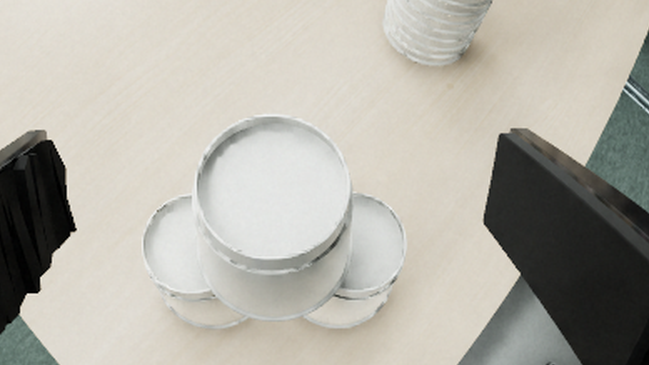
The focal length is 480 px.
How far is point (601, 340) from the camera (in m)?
0.049
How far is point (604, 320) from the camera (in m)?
0.049
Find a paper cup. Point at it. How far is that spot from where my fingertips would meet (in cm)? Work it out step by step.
Where the fingertips would meet: at (279, 178), depth ≈ 8.4 cm
Paper cup: at (257, 230), depth ≈ 17.8 cm
Forward = object depth - fingertip depth = 17.8 - 8.4 = 9.4 cm
Right of the fingertips ≈ -1.0 cm
Down from the fingertips ≈ 1.6 cm
Straight-line distance = √(forward² + right² + down²) = √(9.4² + (-1.0)² + 1.6²) = 9.6 cm
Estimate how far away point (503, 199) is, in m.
0.080
